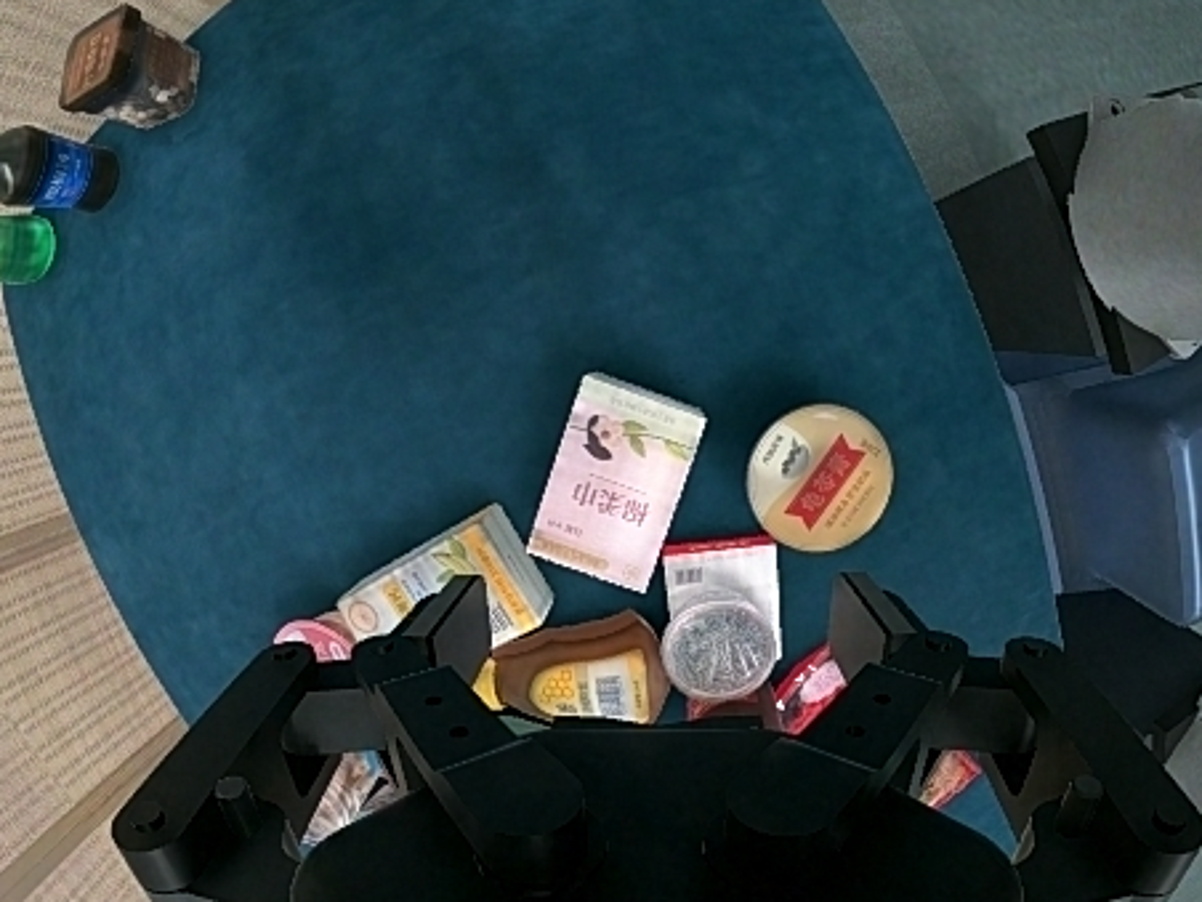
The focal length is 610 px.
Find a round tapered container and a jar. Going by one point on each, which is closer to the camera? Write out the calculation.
Round tapered container: at (796, 498), depth ≈ 29.9 cm
Jar: at (155, 67), depth ≈ 25.3 cm
Comparison: 25.3 < 29.9
Answer: jar
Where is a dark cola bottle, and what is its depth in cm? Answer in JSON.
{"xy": [62, 182], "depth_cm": 25.9}
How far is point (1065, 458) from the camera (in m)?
0.495
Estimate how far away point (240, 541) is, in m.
0.373
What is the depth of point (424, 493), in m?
0.359
